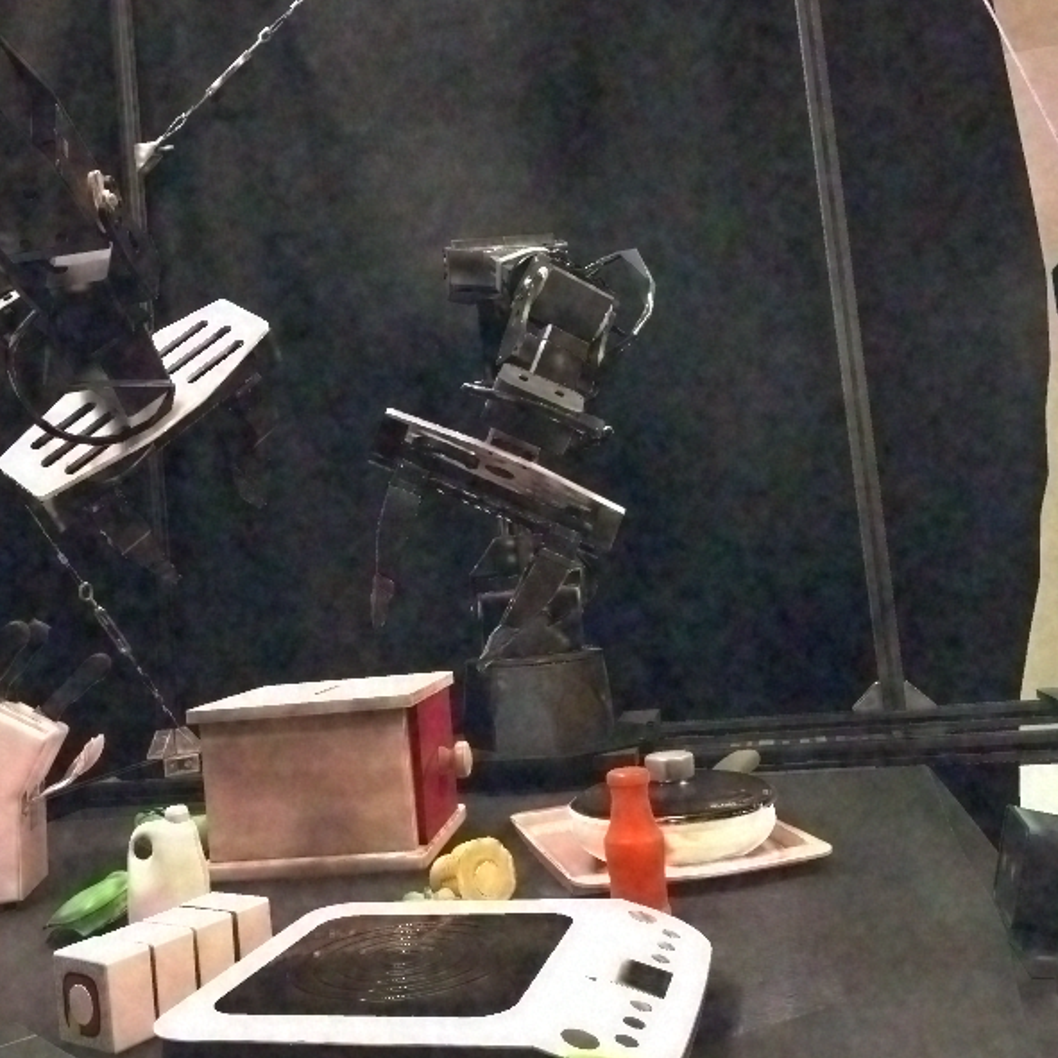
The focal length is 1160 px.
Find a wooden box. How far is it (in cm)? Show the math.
Pixel: (333, 749)
Edges: (204, 789), (470, 768)
Size in pixels = √((470 − 204)² + (789 − 768)²) = 267 px
Physical size ≈ 17.3 cm
Distance from the camera = focal length × physical size ÷ size in pixels = 1160 × 17.3 ÷ 267 = 75.2 cm
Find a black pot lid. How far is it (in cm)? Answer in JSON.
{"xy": [731, 799], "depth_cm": 63.1}
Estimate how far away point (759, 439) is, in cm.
112.9
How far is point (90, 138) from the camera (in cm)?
125.0
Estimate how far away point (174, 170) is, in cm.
129.0
